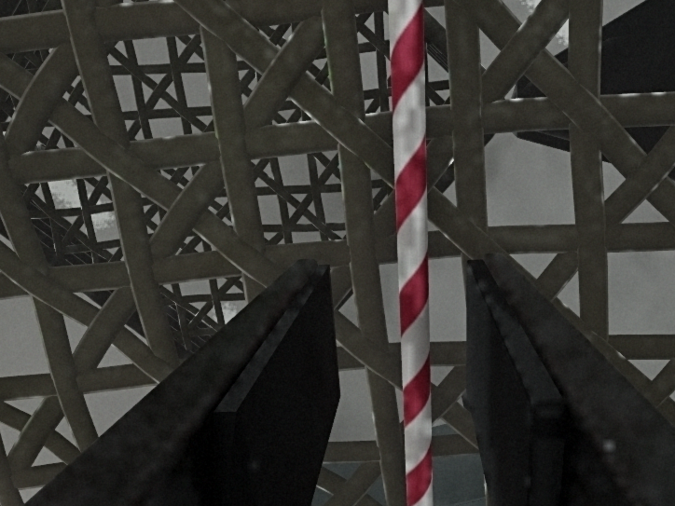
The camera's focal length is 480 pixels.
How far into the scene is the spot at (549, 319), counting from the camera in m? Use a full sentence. The distance from the camera to the spot at (549, 319) is 0.054 m.
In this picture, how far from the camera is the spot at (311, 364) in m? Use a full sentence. The spot at (311, 364) has a depth from the camera of 0.073 m.
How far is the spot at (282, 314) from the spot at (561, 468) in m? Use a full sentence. The segment joining the spot at (282, 314) and the spot at (561, 468) has a length of 0.041 m.
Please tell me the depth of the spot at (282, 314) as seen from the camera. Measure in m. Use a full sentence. The spot at (282, 314) lies at roughly 0.067 m from the camera.
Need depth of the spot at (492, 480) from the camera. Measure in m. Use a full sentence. Judging by eye, the spot at (492, 480) is 0.061 m from the camera.
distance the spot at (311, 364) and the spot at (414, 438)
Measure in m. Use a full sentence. The vector from the spot at (311, 364) to the spot at (414, 438) has a length of 0.050 m.
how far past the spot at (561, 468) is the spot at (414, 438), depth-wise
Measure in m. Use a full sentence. The depth of the spot at (414, 438) exceeds that of the spot at (561, 468) by 0.070 m.
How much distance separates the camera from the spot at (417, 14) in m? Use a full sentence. The spot at (417, 14) appears at a camera distance of 0.089 m.
